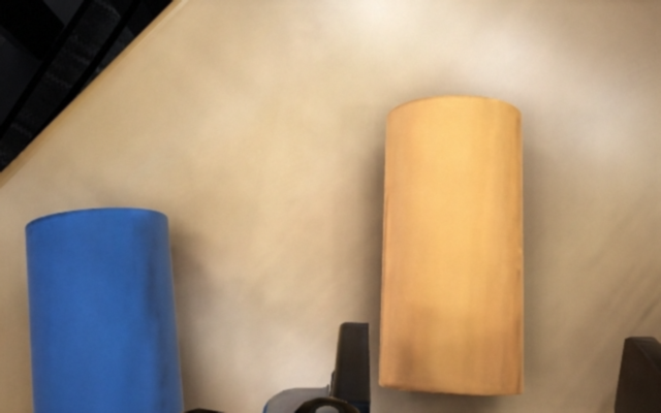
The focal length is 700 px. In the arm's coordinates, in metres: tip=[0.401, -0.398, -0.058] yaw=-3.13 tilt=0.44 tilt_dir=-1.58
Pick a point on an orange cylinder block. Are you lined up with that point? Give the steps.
Orange cylinder block: pixel (433, 192)
Spot straight below the gripper: (484, 358)
Offset right in the image ≈ -0.014 m
Offset up in the image ≈ 0.040 m
Image right, in the arm's axes = (cos(yaw), sin(yaw)) = (cos(-3.13), sin(-3.13)) = (-1.000, -0.012)
Image up, in the arm's axes = (-sin(yaw), cos(yaw)) = (0.012, -1.000)
Move = offset right * image right + offset up * image up = -0.014 * (-1.000, -0.012) + 0.040 * (0.012, -1.000) = (0.014, -0.040) m
Goal = tip + move = (0.401, -0.398) + (0.014, -0.040) = (0.415, -0.438) m
Distance to move = sqrt(0.014^2 + (-0.040)^2) = 0.042 m
Lined up (within 0.02 m)? 0.042 >= 0.02, so no
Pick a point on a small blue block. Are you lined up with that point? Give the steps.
Small blue block: pixel (85, 315)
Spot straight below the gripper: (484, 358)
Offset right in the image ≈ -0.099 m
Offset up in the image ≈ 0.005 m
Image right, in the arm's axes = (cos(yaw), sin(yaw)) = (cos(-3.13), sin(-3.13)) = (-1.000, -0.012)
Image up, in the arm's axes = (-sin(yaw), cos(yaw)) = (0.012, -1.000)
Move = offset right * image right + offset up * image up = -0.099 * (-1.000, -0.012) + 0.005 * (0.012, -1.000) = (0.099, -0.004) m
Goal = tip + move = (0.401, -0.398) + (0.099, -0.004) = (0.500, -0.402) m
Distance to move = sqrt(0.099^2 + (-0.004)^2) = 0.099 m
Lined up (within 0.02 m)? 0.099 >= 0.02, so no
